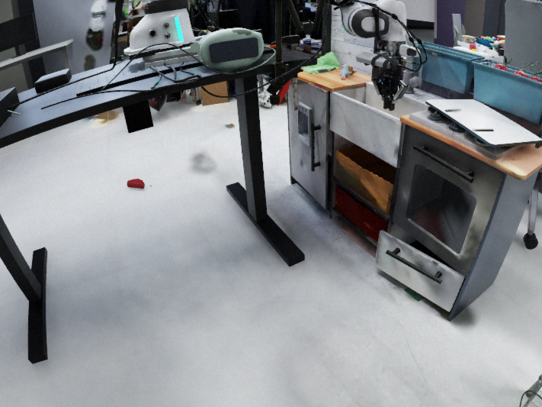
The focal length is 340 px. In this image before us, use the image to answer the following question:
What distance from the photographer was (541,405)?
25.52 inches

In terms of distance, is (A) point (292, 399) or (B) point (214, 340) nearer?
(A) point (292, 399)

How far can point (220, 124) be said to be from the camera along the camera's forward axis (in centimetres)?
245.8

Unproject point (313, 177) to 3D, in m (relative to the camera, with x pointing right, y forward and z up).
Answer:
(0.182, 1.453, 0.110)

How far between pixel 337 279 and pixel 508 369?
66.8 cm

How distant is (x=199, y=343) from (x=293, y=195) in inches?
33.75

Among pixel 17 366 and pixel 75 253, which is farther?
pixel 75 253

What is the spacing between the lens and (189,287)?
119.7 cm

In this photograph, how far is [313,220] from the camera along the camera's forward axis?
1.47 m

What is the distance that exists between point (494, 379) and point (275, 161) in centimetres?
152.4

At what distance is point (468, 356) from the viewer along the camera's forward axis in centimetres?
84.8

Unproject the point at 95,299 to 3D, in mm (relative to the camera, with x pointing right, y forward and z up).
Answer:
(-664, 1153, -363)

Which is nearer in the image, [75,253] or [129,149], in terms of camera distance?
[75,253]

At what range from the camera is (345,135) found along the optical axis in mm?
1157

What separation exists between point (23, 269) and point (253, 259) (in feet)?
2.90

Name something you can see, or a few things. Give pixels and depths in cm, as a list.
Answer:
- headset [221,55]: 76.6 cm

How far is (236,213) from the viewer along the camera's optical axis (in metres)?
1.55

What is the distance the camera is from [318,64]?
1.40 meters
